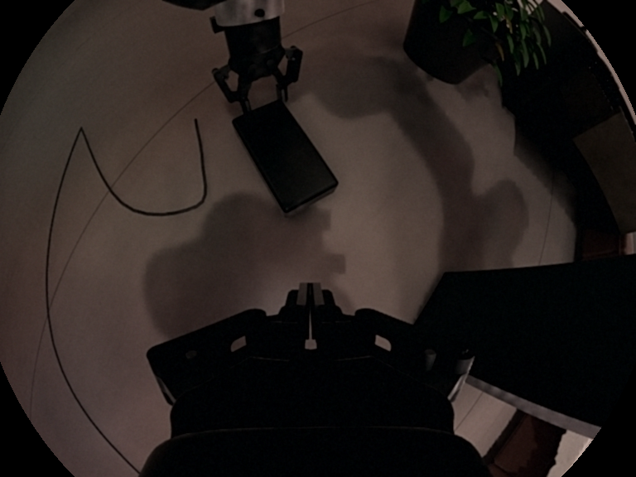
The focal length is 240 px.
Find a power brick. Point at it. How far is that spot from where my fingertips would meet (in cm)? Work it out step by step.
Where the fingertips would meet: pixel (310, 300), depth ≈ 14.9 cm
Power brick: pixel (277, 147), depth ≈ 31.8 cm
Forward = object depth - fingertip depth = 31.8 - 14.9 = 16.9 cm
Right of the fingertips ≈ -5.3 cm
Down from the fingertips ≈ -17.1 cm
Total distance = √(forward² + right² + down²) = √(16.9² + (-5.3)² + (-17.1)²) = 24.6 cm
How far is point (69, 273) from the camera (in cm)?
27.2
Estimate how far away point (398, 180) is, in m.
0.382
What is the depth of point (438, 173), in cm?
39.8
